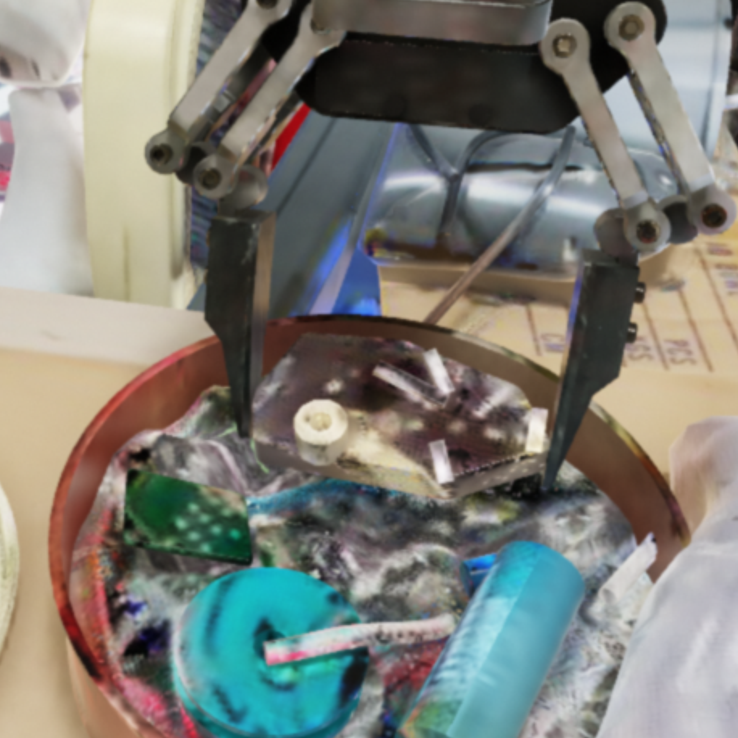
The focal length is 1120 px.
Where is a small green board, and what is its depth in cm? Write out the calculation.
Location: (202, 532)
Endpoints: (124, 506), (249, 528)
Size in the image = √((249 - 124)² + (528 - 506)²) = 127 px
True size ≈ 3.1 cm
Distance from the camera = focal length · true size / size in the image = 1120 · 3.1 / 127 = 27.3 cm
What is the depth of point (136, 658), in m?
0.262
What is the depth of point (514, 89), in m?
0.247
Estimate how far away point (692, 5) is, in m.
0.604
